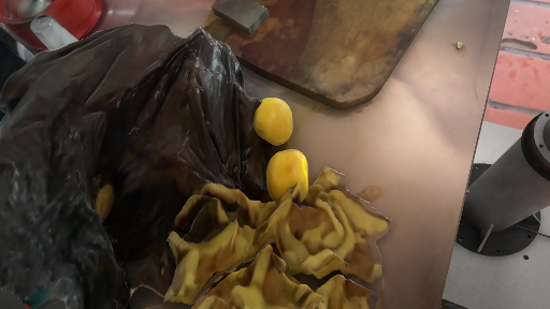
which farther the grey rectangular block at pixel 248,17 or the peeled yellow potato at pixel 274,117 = The grey rectangular block
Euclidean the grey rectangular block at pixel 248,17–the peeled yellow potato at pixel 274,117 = 183 millimeters
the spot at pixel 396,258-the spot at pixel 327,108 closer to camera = The spot at pixel 396,258
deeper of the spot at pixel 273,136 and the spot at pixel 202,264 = The spot at pixel 273,136
